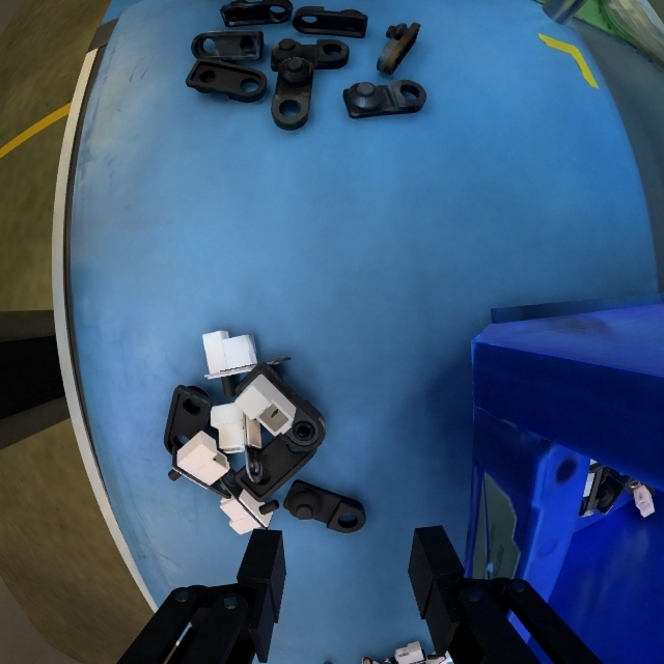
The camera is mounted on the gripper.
What's the z-distance of the white connector at pixel 283,408 from the camera in cm? Format: JSON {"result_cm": 13.0}
What's the z-distance of the black bracket at pixel 321,508 from the camera in cm? Format: JSON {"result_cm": 15.6}
What's the z-distance of the point at 562,411 from the camera in cm? Format: JSON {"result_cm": 6.1}
What's the z-distance of the point at 261,392 from the camera in cm? Format: JSON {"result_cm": 12.3}
What's the z-distance of the point at 506,388 from the camera in cm? Format: JSON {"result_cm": 8.3}
